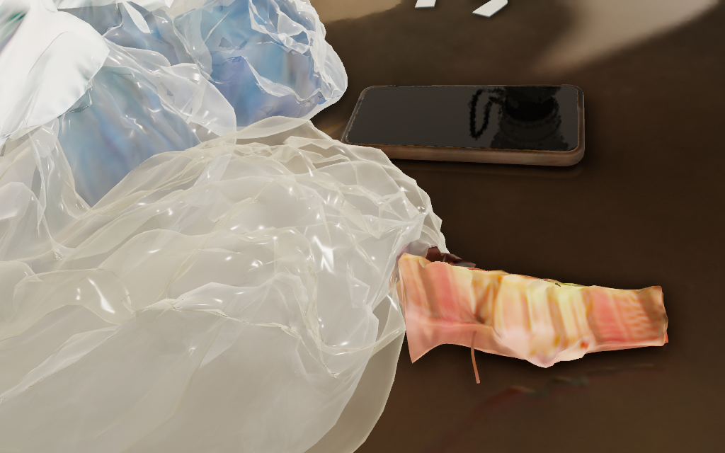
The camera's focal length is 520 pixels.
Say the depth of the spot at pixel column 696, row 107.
About 35.6 centimeters
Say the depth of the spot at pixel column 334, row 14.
About 55.4 centimeters
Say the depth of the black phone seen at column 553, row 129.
About 34.7 centimeters
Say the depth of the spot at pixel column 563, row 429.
About 22.3 centimeters
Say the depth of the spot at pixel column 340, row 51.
About 49.4 centimeters
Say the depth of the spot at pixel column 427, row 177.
About 35.0 centimeters
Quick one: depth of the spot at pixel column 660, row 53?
About 40.8 centimeters
